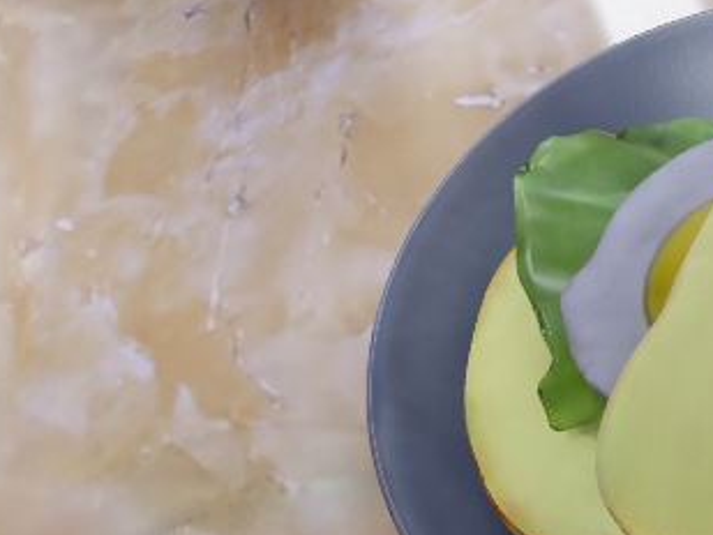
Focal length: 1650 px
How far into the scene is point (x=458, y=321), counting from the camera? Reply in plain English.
Along the camera's viewing axis, point (x=458, y=321) is 36.6 cm out.

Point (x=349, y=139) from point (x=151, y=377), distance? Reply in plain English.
The estimated distance from point (x=151, y=377) to point (x=349, y=139) is 8.0 cm.

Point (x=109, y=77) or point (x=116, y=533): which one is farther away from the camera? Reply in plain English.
Looking at point (x=109, y=77) and point (x=116, y=533), the one further back is point (x=109, y=77).

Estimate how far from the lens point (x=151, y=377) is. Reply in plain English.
The distance from the camera to point (x=151, y=377) comes out to 40.2 cm.

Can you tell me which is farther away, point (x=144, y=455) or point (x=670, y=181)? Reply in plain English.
From the camera's viewpoint, the farther of point (x=144, y=455) and point (x=670, y=181) is point (x=144, y=455).

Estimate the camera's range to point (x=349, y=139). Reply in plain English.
The distance between the lens and point (x=349, y=139) is 42.8 cm.

